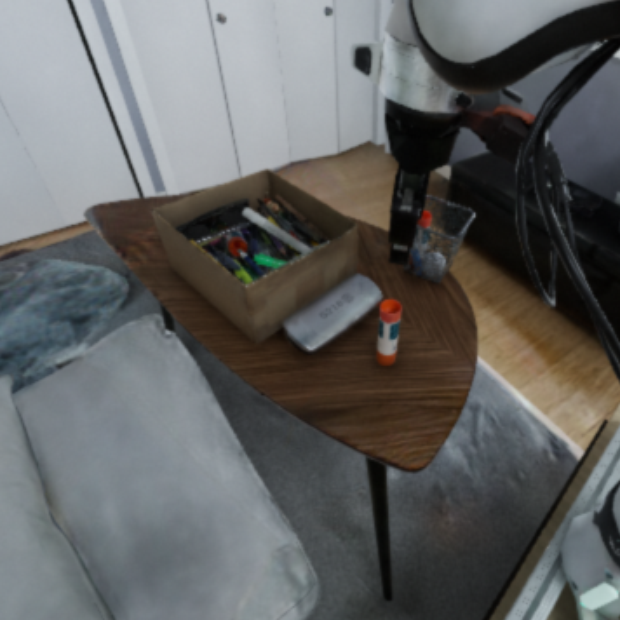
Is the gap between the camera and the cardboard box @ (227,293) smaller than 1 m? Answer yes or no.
yes
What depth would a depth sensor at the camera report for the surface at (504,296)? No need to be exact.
about 1.99 m
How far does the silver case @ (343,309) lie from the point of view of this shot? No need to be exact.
about 0.63 m
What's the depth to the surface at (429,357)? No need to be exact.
about 0.59 m
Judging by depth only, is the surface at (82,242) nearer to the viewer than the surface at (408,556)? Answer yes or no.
no
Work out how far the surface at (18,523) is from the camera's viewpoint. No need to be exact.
about 0.73 m
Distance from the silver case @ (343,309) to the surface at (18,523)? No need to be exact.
about 0.54 m
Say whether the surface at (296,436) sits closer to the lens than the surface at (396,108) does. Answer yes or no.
no
